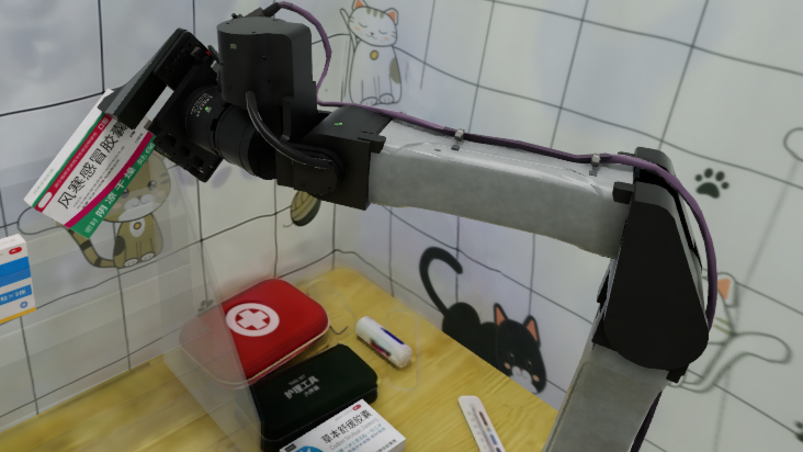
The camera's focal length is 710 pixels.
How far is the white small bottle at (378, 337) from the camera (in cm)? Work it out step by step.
Actual span ≈ 8.8 cm
Opposite edges: (357, 321), (408, 360)
Apparent span = sqrt((408 - 357)^2 + (360 - 321)^2) = 64 px
Depth = focal length * actual span / apparent span = 710 * 8.8 / 64 = 97.6 cm
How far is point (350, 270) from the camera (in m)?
1.149
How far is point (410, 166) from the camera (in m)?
0.524
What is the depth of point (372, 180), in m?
0.536
